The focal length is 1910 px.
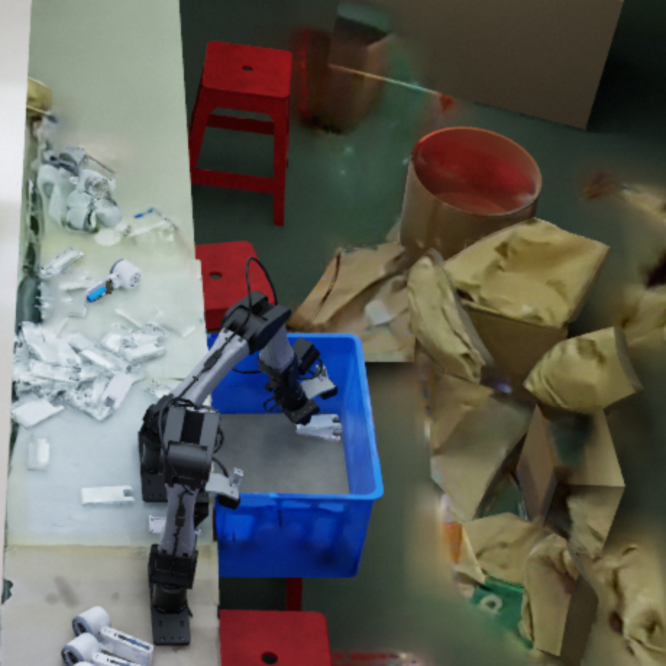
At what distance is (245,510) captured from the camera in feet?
13.072

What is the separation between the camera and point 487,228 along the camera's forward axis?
541.7 cm

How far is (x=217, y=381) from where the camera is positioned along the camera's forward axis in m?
3.897

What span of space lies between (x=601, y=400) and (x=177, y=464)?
1.942 meters

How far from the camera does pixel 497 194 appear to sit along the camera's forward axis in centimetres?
580.2

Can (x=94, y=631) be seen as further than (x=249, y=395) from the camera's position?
No

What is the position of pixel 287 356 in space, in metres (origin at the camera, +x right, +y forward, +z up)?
(-0.098, 4.117, -0.051)

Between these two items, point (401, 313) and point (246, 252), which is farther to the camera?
point (401, 313)

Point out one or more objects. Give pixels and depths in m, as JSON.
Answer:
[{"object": "red stool", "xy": [271, 68], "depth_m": 5.680}]

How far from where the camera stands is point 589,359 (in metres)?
5.090

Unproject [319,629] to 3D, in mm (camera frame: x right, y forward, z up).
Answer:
(-29, 4043, -625)

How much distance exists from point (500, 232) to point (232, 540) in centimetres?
156.7

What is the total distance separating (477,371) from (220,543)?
120.8 cm

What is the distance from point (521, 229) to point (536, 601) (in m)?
1.136

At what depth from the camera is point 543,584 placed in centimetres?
462.5

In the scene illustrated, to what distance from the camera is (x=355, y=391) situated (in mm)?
4326

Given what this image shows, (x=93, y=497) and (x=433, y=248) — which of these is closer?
(x=93, y=497)

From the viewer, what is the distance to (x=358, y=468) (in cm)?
423.7
